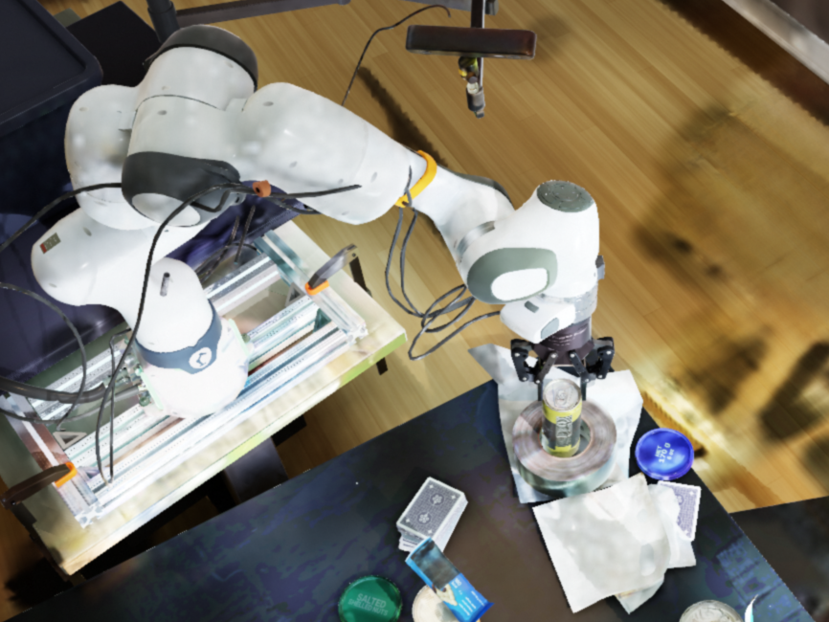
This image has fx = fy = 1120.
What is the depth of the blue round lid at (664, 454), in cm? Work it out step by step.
True span ≈ 8.7 cm
Opposite edges: (634, 454), (693, 454)
Apparent span = 693 - 634 = 59 px
Distance = focal length · true span / apparent span = 1120 · 8.7 / 59 = 165.2 cm
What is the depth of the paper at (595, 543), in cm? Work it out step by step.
True span ≈ 16.3 cm
Opposite edges: (552, 560), (660, 519)
Apparent span = √((660 - 552)² + (560 - 519)²) = 116 px
Distance = focal length · true span / apparent span = 1120 · 16.3 / 116 = 157.4 cm
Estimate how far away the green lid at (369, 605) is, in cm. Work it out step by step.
True span ≈ 8.7 cm
Opposite edges: (340, 620), (399, 591)
Apparent span = √((399 - 340)² + (620 - 591)²) = 66 px
Distance = focal length · true span / apparent span = 1120 · 8.7 / 66 = 147.6 cm
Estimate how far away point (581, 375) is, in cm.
152.6
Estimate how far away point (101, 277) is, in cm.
138.3
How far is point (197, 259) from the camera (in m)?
1.869
